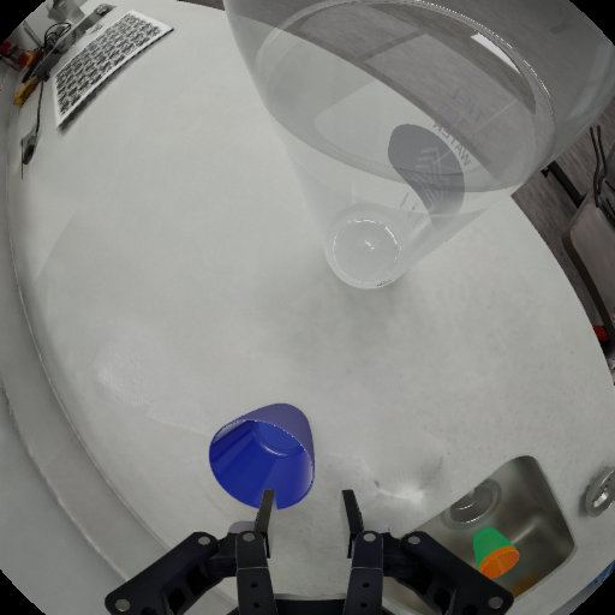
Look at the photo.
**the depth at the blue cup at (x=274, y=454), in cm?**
about 23.5 cm

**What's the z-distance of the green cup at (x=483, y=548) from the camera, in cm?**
about 29.1 cm

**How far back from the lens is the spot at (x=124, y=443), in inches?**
about 10.8 in

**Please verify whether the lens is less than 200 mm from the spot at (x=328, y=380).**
nope

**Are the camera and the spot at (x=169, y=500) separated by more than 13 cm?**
yep

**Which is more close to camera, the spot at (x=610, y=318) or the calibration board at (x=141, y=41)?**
the spot at (x=610, y=318)

